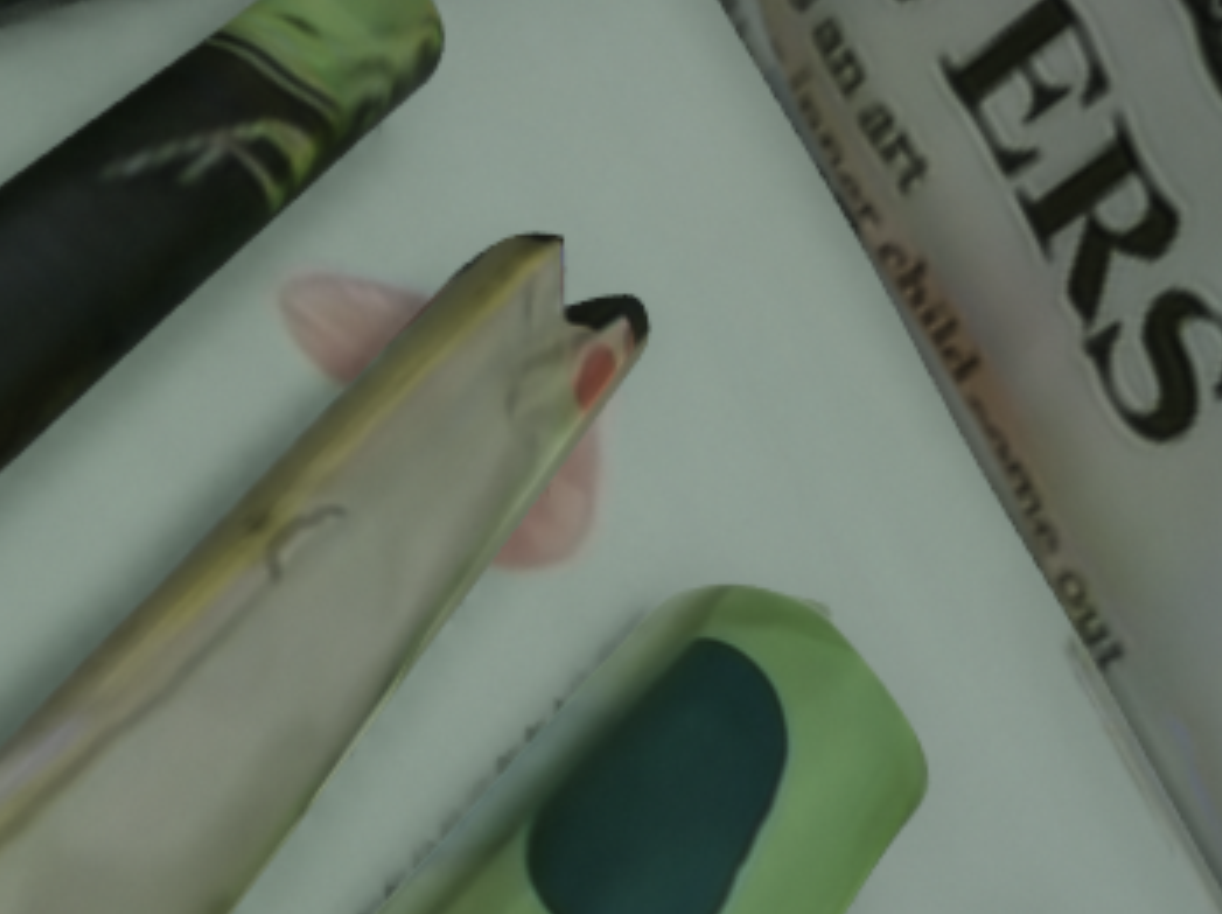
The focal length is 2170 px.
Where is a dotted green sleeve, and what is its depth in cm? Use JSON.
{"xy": [670, 810], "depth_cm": 40.9}
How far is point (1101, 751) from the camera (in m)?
0.567
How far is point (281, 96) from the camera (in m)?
0.436
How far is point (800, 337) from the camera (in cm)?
56.8
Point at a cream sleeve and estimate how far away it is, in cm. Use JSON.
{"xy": [446, 446], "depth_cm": 40.7}
